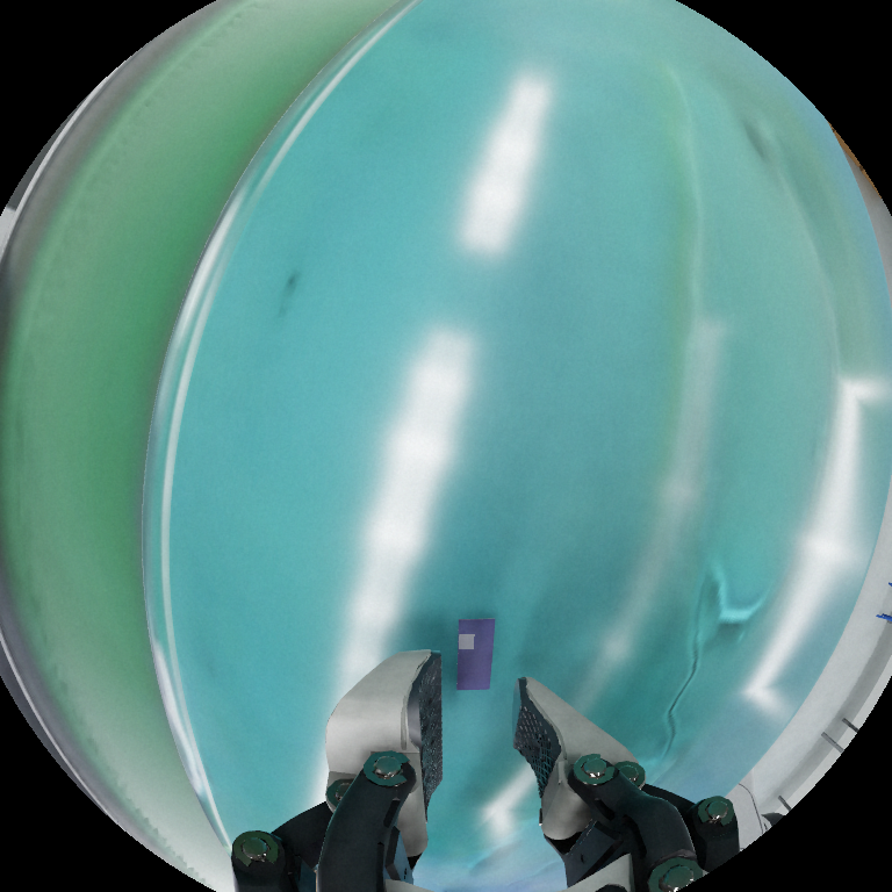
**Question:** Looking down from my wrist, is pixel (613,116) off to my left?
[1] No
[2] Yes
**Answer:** [1] No

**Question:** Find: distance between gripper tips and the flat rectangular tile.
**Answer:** 1.2 cm

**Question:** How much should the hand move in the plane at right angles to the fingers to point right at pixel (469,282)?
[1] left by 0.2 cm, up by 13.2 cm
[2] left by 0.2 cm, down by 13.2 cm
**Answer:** [1] left by 0.2 cm, up by 13.2 cm

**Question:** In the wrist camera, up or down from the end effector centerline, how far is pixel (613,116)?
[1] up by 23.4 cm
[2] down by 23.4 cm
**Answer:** [1] up by 23.4 cm

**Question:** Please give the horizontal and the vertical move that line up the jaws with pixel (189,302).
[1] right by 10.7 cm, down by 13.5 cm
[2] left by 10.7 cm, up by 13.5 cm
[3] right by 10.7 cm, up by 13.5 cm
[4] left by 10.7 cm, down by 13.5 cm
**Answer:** [2] left by 10.7 cm, up by 13.5 cm

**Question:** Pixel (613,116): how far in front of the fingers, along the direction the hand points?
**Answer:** 0.7 cm

